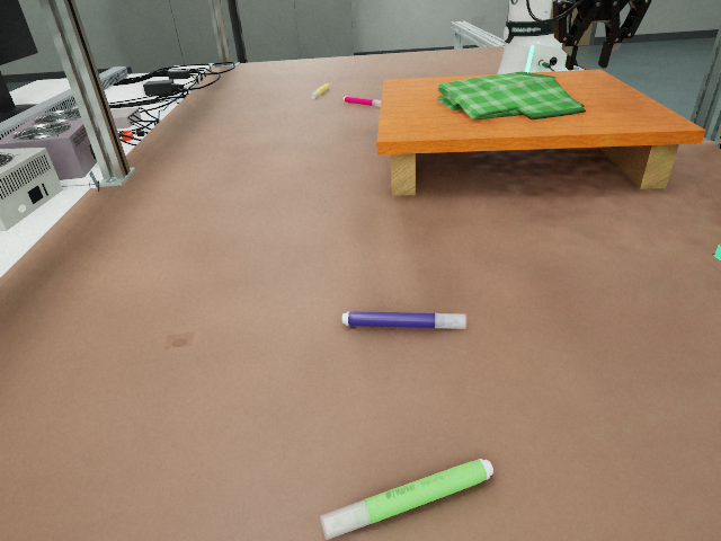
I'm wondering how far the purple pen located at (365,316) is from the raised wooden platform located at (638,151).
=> 57.3 cm
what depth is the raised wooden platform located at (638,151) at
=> 79.1 cm
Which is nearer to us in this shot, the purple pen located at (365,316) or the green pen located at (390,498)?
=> The green pen
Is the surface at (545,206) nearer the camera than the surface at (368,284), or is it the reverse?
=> The surface at (368,284)
